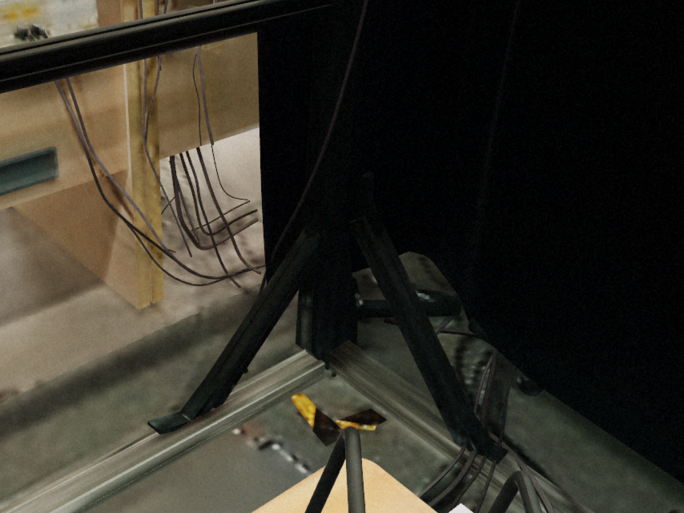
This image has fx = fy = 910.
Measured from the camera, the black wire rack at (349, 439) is 252mm away.
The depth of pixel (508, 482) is 271mm.
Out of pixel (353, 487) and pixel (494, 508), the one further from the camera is pixel (494, 508).
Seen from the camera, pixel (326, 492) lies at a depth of 268mm.
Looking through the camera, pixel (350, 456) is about 246mm away.
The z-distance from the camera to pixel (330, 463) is 264mm.
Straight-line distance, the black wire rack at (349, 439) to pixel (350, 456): 7mm.
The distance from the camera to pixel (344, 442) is 260mm.
